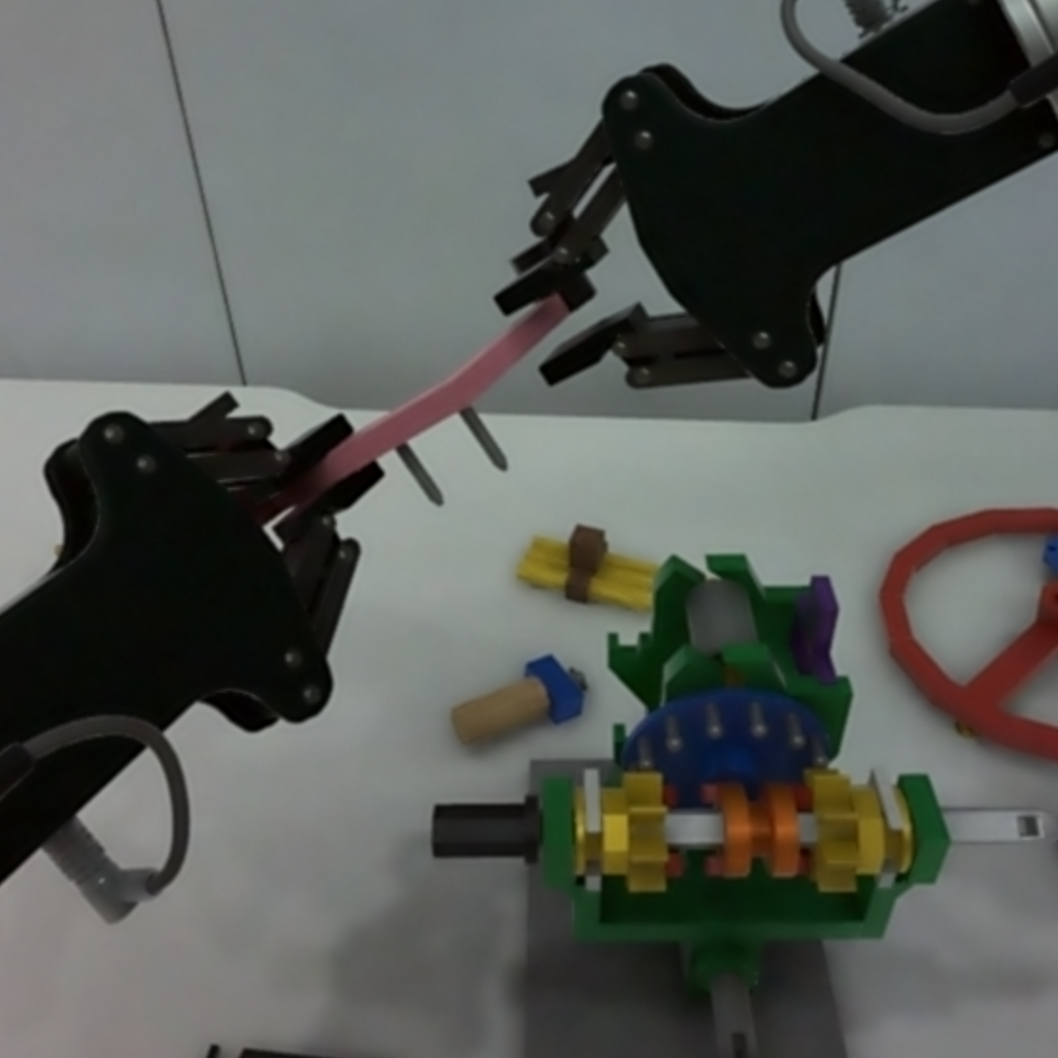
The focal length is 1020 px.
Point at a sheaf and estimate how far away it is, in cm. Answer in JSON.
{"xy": [592, 578], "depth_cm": 54.4}
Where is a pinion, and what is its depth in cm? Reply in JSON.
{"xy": [620, 814], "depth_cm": 31.6}
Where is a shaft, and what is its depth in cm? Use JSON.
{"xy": [511, 821], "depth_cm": 32.0}
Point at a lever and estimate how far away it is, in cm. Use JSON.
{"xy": [402, 421], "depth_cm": 27.9}
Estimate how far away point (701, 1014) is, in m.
0.364
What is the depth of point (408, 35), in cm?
57.8
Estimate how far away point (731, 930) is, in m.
0.343
